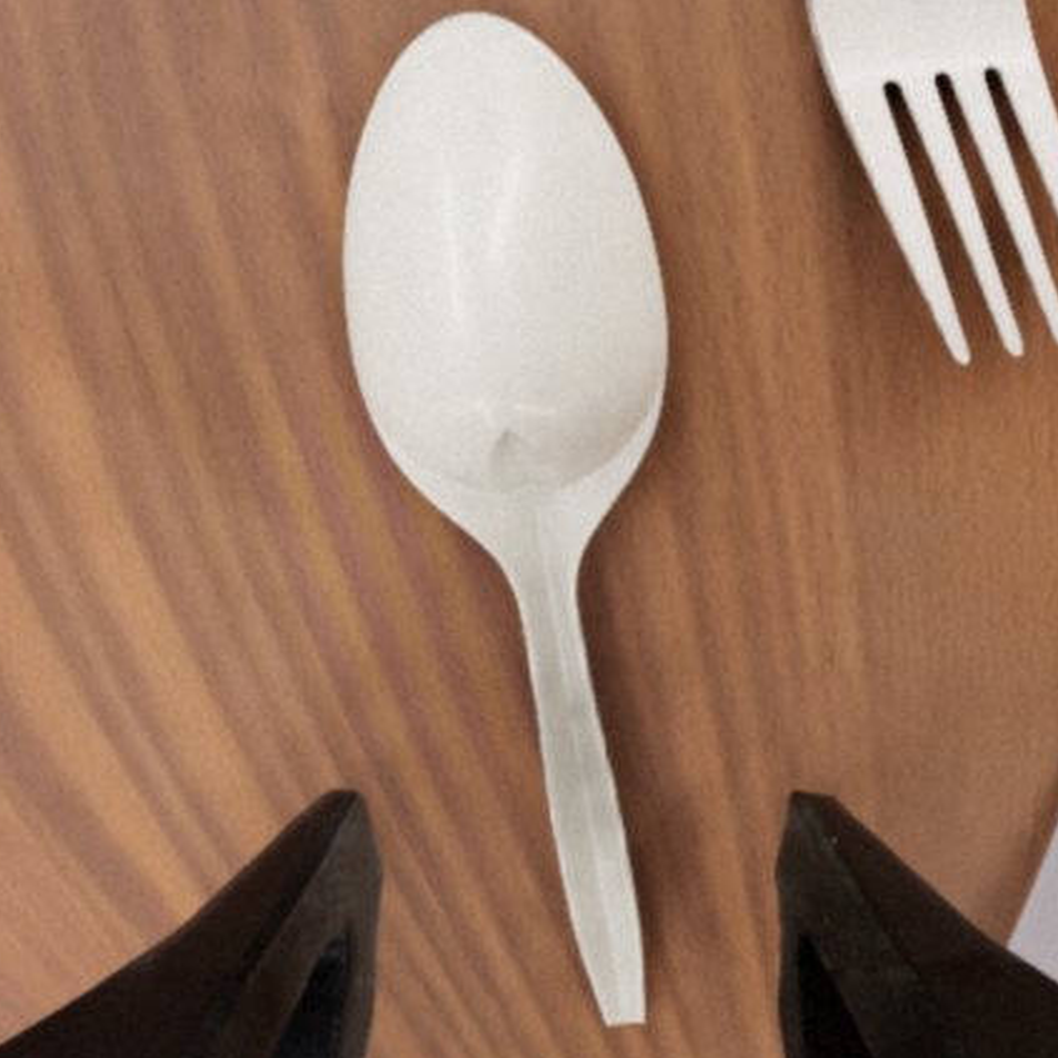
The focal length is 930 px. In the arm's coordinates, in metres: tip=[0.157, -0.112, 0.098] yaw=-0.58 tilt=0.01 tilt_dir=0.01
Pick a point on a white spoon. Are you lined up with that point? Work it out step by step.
White spoon: pixel (529, 286)
Spot straight below the gripper: (576, 683)
Error right in the image ~ -0.005 m
Error up in the image ~ 0.055 m
Image right, in the arm's axes = (cos(yaw), sin(yaw)) = (cos(-0.58), sin(-0.58)) = (0.836, -0.548)
Image up, in the arm's axes = (-sin(yaw), cos(yaw)) = (0.548, 0.836)
Move = error right * image right + error up * image up = -0.005 * (0.836, -0.548) + 0.055 * (0.548, 0.836) = (0.026, 0.049) m
New position = tip + move = (0.157, -0.112) + (0.026, 0.049) = (0.183, -0.063) m
Length of the move = sqrt(0.026**2 + 0.049**2) = 0.055 m
Lined up (within 0.02 m)? 0.055 >= 0.02, so no
